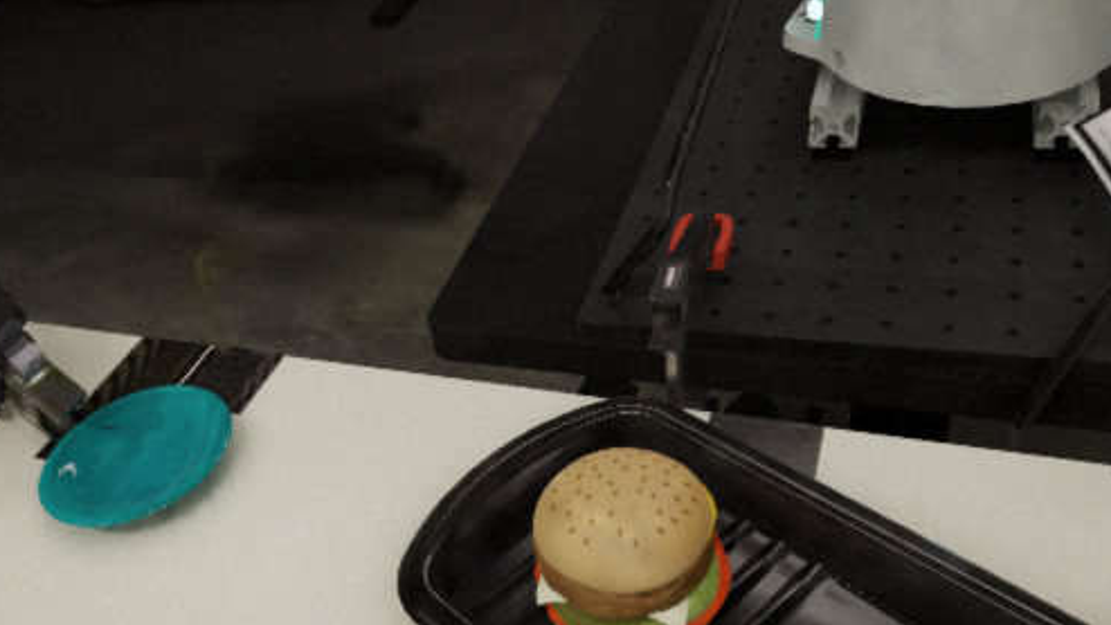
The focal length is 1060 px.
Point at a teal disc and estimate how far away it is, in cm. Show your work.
Location: (136, 448)
Opposite edges: (42, 503), (229, 409)
Size in pixels = √((229 - 42)² + (503 - 409)²) = 209 px
Physical size ≈ 10.6 cm
Distance from the camera = focal length · physical size / size in pixels = 1060 · 10.6 / 209 = 53.8 cm
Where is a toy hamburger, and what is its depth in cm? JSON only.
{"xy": [617, 529], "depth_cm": 37.9}
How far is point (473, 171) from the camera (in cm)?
222.8
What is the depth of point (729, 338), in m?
0.520
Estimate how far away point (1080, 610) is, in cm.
38.9
